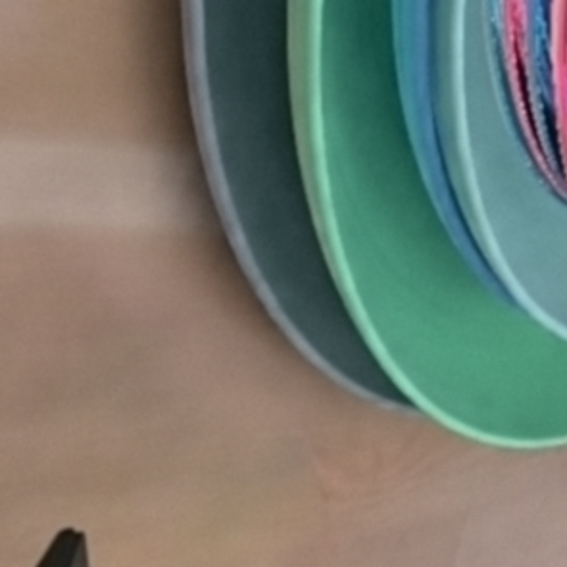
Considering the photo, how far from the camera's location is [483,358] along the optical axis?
336 millimetres

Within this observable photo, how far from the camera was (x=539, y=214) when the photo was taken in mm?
316

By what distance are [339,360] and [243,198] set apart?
2.03 inches

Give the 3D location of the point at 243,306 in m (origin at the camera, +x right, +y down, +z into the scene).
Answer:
(-0.009, 0.005, 0.308)

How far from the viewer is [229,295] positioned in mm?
304

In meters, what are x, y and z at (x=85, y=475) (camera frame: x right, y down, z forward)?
(-0.040, 0.039, 0.294)

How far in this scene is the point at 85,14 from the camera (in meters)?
0.251

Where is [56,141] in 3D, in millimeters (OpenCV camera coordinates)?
(-41, -26, 258)

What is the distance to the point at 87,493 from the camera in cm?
29.6

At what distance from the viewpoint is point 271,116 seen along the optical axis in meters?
0.285

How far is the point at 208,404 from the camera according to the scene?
312mm

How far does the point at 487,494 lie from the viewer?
410 millimetres

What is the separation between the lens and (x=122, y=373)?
29.1 centimetres

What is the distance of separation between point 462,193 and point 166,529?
107mm
